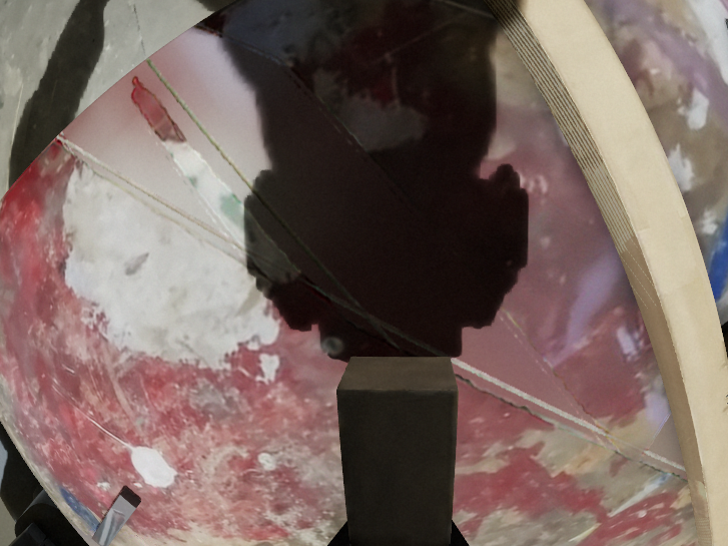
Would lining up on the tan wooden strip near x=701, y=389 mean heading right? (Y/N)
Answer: Y
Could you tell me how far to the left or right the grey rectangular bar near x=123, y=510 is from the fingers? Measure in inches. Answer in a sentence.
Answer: The off-center distance of the grey rectangular bar near x=123, y=510 from the gripper centerline is 5.6 in left.
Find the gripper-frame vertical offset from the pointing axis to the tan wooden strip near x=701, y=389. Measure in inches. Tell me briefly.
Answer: Move the gripper 0.6 in up.
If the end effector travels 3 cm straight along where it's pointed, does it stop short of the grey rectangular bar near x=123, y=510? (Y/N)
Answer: Y
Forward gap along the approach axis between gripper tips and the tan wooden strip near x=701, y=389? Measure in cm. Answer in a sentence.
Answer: The remaining forward travel before the fingers are even with the tan wooden strip near x=701, y=389 is 4.2 cm.
